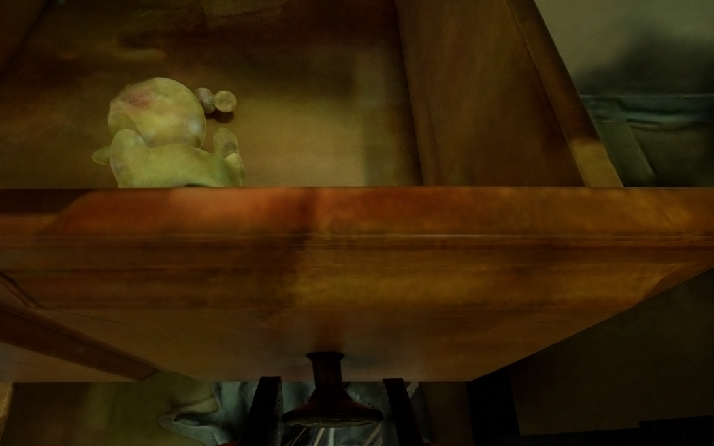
### Tell me how far into the scene point (210, 326) sits, measured from the camera. Give it in mm.
93

### depth of point (112, 95)
Give it in mm.
262

### quick q: the rounded toy at (155, 107) farther from cam than point (635, 1)?
no

